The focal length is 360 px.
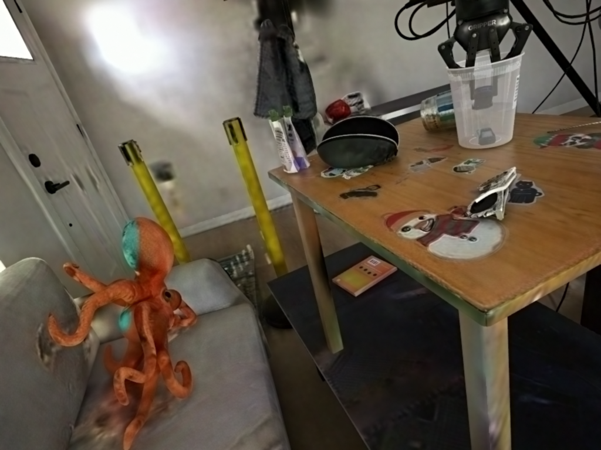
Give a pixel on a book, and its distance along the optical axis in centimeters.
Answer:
[358, 282], 124.9 centimeters

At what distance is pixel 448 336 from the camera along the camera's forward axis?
0.966 m

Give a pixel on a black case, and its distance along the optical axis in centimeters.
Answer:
(370, 137), 66.8 centimeters

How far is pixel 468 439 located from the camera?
72.6 cm

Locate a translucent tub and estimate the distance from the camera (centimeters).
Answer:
(480, 98), 58.6 centimeters

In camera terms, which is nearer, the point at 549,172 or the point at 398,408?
the point at 549,172

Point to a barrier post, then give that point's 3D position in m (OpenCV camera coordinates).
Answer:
(242,153), at (-0.245, -0.303, 1.548)

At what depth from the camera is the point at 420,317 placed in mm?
1052

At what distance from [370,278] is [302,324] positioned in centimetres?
29.1

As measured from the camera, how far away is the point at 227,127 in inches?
59.46

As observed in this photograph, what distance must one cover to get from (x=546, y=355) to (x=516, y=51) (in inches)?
26.84

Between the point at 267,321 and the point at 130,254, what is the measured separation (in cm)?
84.9

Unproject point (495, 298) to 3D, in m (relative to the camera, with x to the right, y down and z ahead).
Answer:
(0.166, 0.063, 0.312)

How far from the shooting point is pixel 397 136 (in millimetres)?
698

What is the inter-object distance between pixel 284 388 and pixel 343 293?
1.668 ft

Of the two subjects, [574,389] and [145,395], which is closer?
[574,389]

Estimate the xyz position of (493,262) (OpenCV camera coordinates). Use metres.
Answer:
(0.188, 0.036, 0.355)

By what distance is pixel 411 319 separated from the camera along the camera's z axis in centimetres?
105.3

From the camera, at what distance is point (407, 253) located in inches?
15.88

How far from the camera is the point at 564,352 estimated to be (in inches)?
33.28

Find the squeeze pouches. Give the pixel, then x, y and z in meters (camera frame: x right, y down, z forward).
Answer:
(290,128), at (-0.021, -0.201, 0.755)

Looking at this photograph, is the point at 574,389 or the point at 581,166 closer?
the point at 581,166
